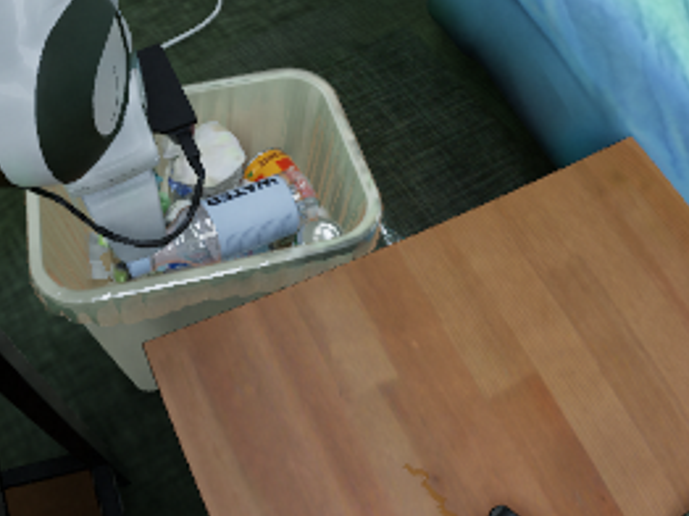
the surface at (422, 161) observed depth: 1106 mm
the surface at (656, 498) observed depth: 394 mm
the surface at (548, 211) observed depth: 503 mm
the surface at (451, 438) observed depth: 407 mm
